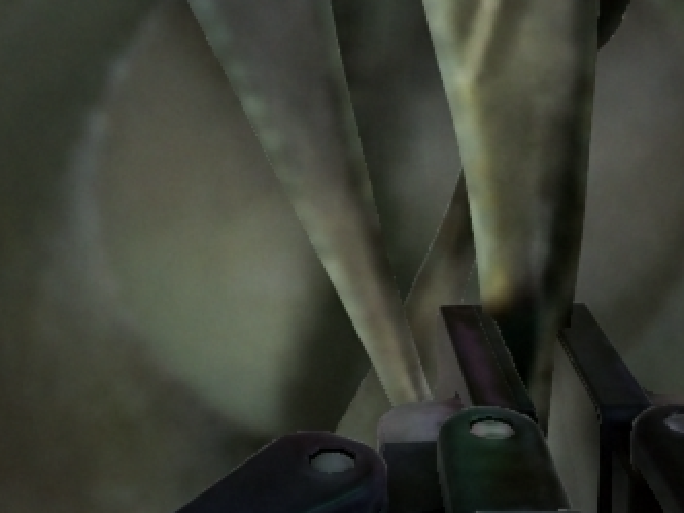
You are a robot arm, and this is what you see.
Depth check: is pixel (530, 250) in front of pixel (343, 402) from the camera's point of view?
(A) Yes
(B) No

A

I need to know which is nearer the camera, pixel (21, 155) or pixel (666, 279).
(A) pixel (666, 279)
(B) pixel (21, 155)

B

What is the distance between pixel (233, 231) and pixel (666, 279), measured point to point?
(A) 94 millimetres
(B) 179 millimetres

A

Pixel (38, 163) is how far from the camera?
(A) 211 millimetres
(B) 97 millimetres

A

